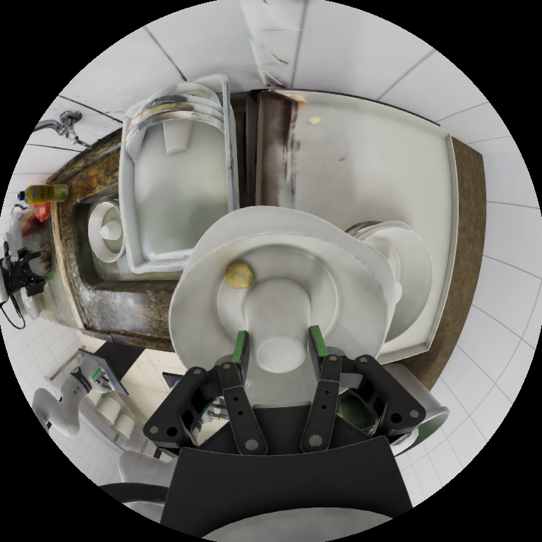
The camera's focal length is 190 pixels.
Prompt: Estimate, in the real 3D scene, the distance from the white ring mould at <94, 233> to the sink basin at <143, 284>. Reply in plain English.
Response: Straight-line distance, the white ring mould at <94, 233> to the sink basin at <143, 284>: 264 mm.

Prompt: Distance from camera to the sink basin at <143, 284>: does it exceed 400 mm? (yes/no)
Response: Yes

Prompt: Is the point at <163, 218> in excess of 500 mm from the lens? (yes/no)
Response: No

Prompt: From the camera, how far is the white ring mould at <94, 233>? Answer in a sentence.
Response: The camera is separated from the white ring mould at <94, 233> by 426 mm.

